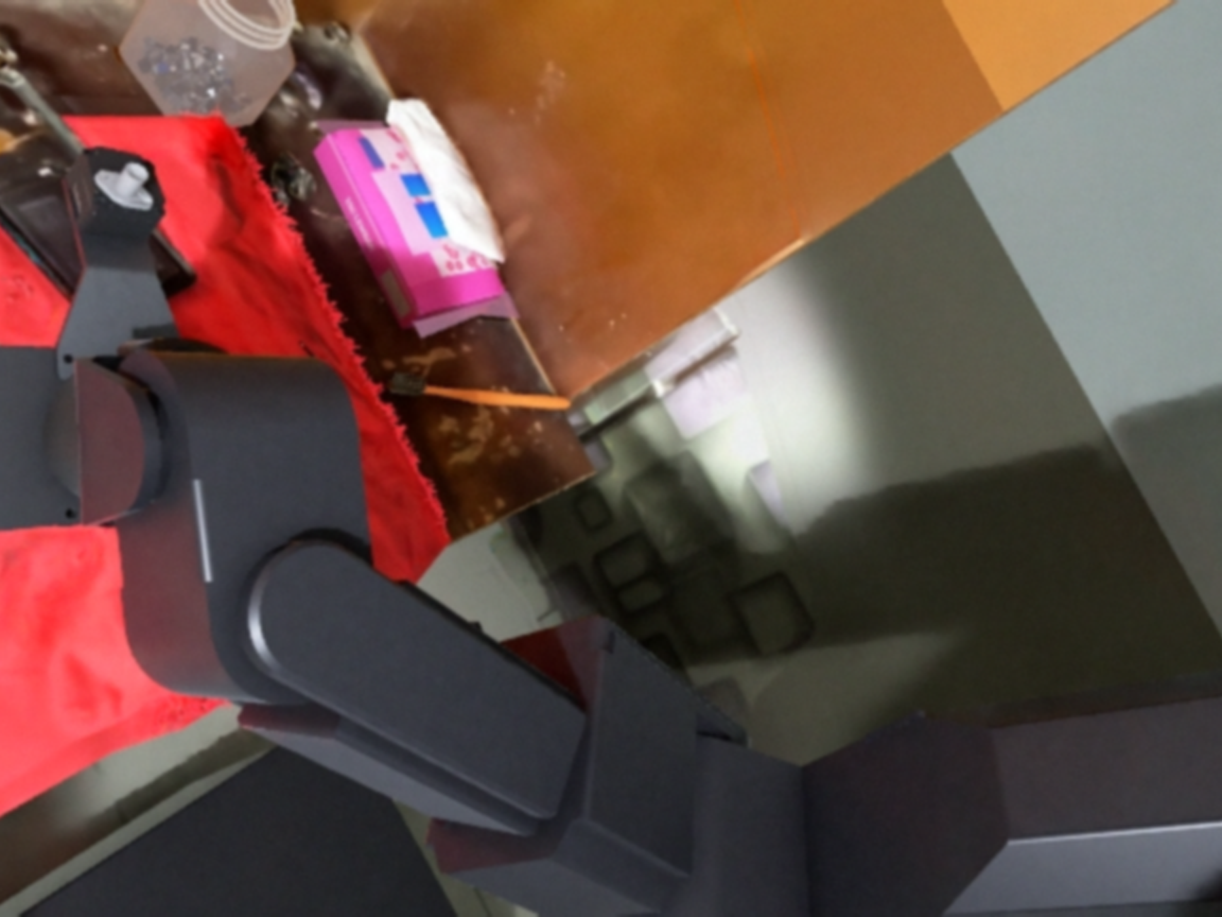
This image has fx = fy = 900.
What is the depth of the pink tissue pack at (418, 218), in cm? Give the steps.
Physical size ≈ 18.4 cm
Edge pixels: (370, 121), (468, 318)
Apparent size = √((468 - 370)² + (318 - 121)²) = 220 px
Depth = focal length · physical size / apparent size = 900 · 18.4 / 220 = 75.3 cm
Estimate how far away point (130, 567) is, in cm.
28.8
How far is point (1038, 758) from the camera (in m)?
0.354
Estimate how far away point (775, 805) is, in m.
0.441
